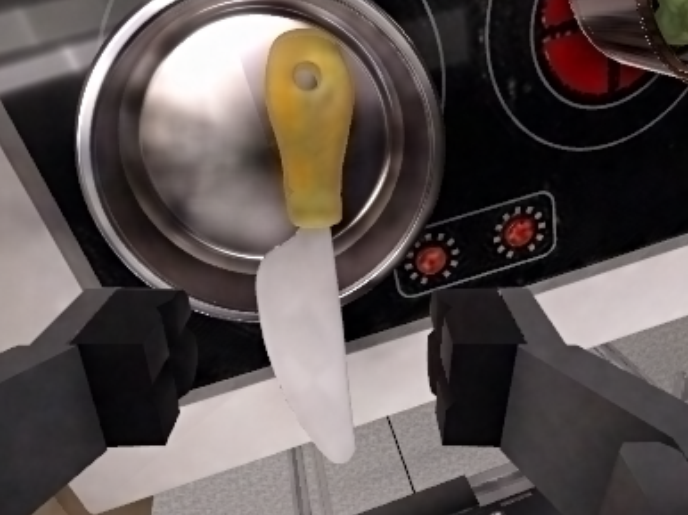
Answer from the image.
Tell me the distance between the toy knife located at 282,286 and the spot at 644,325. approx 18.5 cm
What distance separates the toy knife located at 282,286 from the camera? 14.9 cm from the camera.
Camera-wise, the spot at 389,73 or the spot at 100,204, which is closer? The spot at 100,204, it seems.
